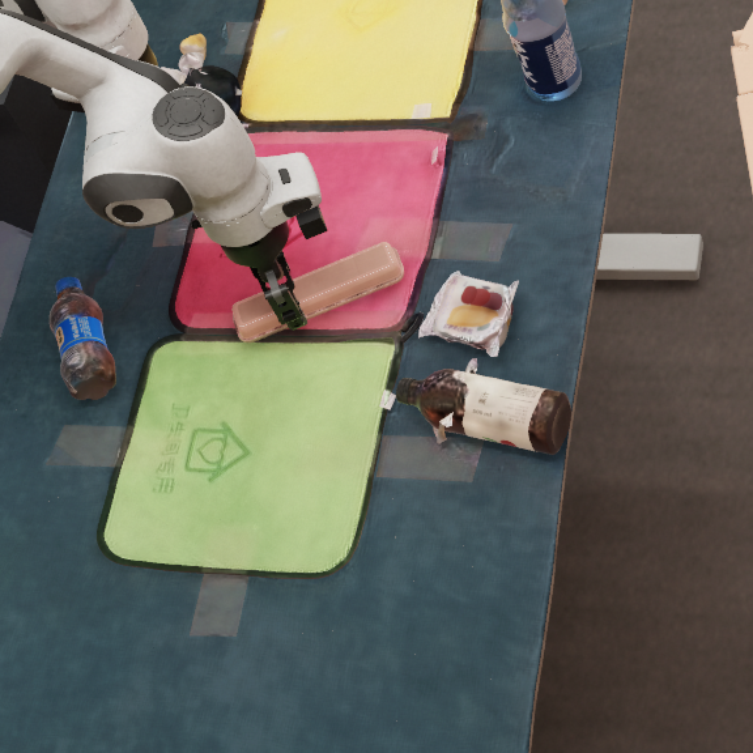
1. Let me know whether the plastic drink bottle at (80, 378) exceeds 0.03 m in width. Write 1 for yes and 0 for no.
1
